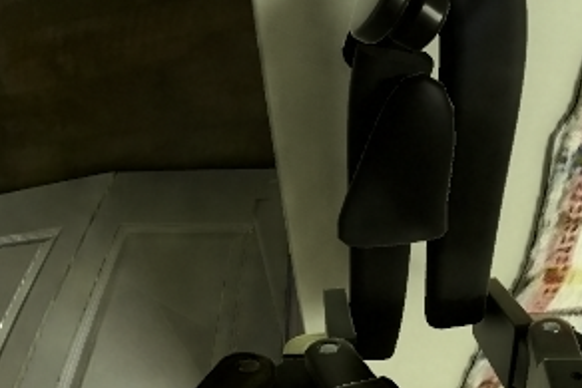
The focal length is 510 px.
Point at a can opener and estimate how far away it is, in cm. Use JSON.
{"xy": [457, 168], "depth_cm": 11.5}
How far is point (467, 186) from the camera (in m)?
0.119
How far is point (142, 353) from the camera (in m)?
0.801
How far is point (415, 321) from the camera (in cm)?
21.5
